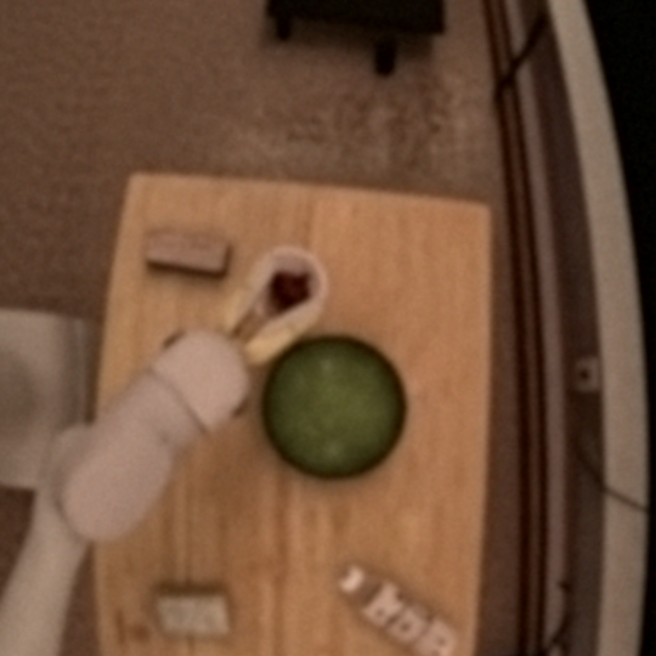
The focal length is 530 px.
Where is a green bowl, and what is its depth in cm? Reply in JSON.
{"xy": [339, 427], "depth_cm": 75.9}
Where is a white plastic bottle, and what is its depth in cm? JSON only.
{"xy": [391, 609], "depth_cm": 66.6}
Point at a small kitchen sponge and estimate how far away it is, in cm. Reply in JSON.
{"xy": [199, 609], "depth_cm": 64.7}
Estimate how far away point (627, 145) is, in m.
1.016
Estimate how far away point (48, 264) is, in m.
1.145
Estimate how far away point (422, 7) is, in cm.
131.3
